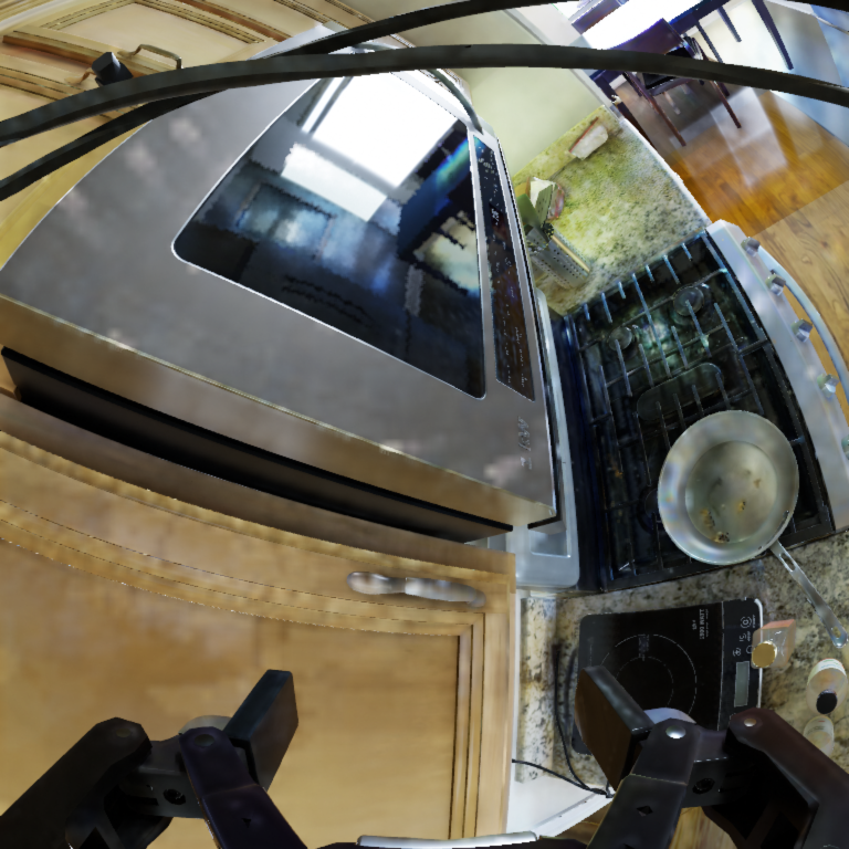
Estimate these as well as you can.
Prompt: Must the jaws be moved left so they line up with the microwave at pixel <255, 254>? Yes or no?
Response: Yes.

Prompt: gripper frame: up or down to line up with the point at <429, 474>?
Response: Up.

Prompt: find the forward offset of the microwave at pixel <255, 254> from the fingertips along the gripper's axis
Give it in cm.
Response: 7.8 centimeters.

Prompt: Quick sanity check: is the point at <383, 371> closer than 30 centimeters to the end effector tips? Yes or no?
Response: Yes.

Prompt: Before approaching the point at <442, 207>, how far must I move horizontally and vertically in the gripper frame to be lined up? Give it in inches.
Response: Right 0.6 inches / up 12.6 inches.

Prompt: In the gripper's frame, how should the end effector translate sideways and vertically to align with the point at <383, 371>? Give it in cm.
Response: Left 2.8 centimeters / up 12.6 centimeters.

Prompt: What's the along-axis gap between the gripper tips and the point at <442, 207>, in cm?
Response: 22.5 centimeters.

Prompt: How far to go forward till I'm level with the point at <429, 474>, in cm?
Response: 12.5 centimeters.

